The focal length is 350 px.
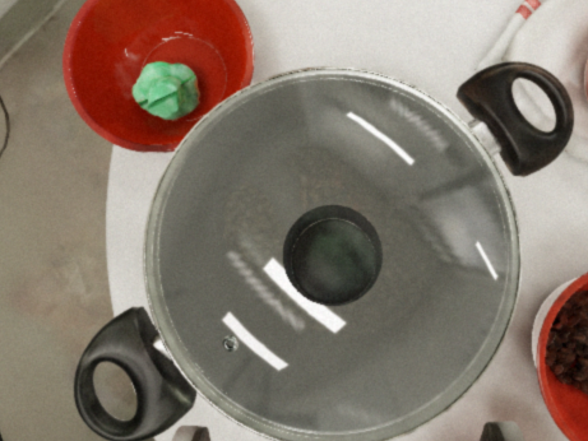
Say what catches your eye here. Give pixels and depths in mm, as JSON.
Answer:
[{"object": "glass pot lid", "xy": [268, 219], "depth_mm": 218}, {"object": "black pot", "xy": [152, 371], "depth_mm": 261}]

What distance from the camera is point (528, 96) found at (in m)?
0.305

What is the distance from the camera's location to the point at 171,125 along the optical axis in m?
0.347

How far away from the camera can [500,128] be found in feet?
0.736

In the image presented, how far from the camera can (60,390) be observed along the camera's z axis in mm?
1188

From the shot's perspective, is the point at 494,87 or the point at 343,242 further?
the point at 494,87

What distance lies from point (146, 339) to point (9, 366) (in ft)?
4.033

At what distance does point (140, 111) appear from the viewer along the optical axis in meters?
0.346

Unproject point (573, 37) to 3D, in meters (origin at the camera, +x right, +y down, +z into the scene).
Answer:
(0.275, -0.180, 0.298)

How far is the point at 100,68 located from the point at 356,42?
245 mm

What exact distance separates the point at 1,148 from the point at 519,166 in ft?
4.653

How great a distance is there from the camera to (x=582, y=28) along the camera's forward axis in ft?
0.974

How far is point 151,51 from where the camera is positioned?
34.7cm

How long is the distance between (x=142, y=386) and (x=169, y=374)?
0.055 feet

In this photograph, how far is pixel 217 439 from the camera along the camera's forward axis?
14.64 inches

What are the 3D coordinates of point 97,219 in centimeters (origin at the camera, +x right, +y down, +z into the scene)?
(-58.5, -2.0, 114.4)
